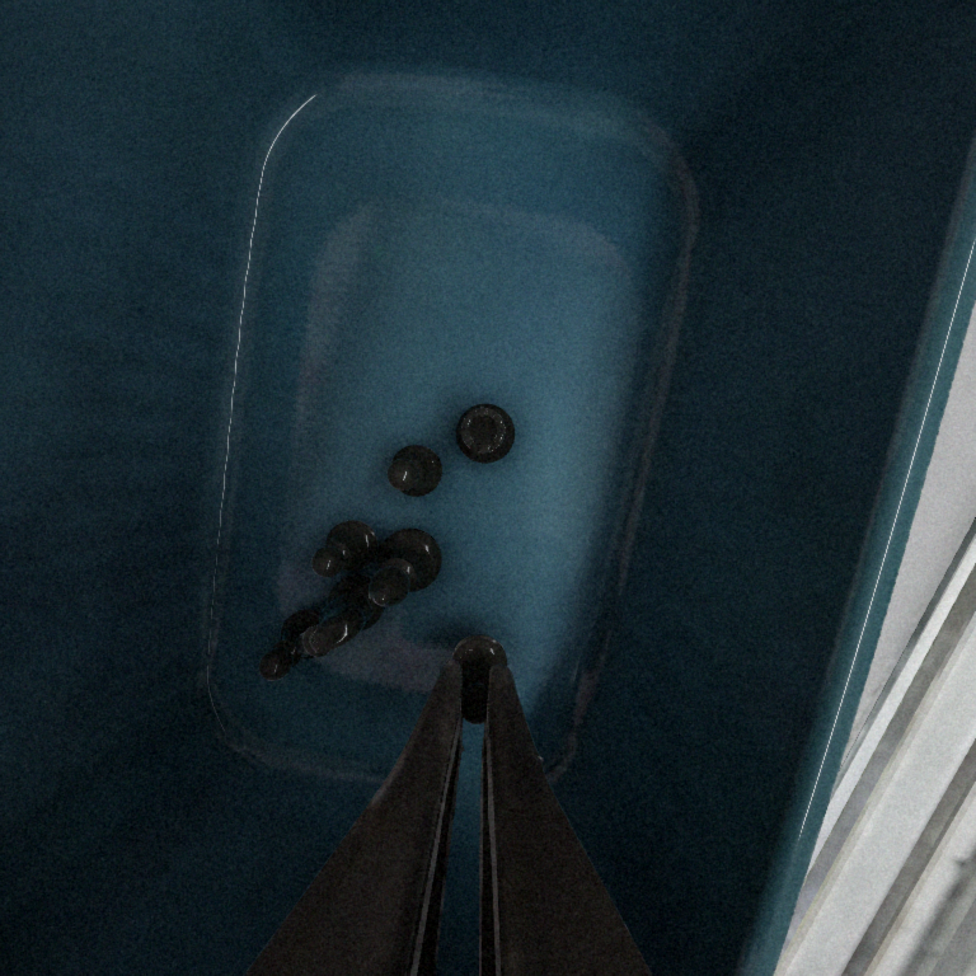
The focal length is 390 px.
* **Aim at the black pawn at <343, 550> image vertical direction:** Up.
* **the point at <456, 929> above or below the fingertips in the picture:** Below.
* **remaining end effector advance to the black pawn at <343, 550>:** 0.02 m.
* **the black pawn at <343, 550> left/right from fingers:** Left by 0.04 m.
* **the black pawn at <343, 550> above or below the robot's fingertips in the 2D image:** Above.
